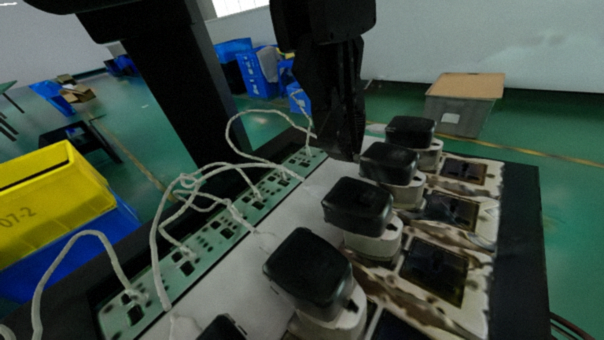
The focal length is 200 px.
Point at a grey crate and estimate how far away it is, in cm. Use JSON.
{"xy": [448, 121], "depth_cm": 154.3}
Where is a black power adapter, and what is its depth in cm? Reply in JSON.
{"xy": [346, 210], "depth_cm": 16.0}
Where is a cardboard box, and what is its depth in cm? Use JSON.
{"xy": [473, 81], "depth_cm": 155.6}
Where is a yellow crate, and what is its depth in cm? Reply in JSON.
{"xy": [37, 216], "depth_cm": 90.1}
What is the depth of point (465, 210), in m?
0.199
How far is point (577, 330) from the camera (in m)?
0.181
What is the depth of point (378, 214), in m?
0.151
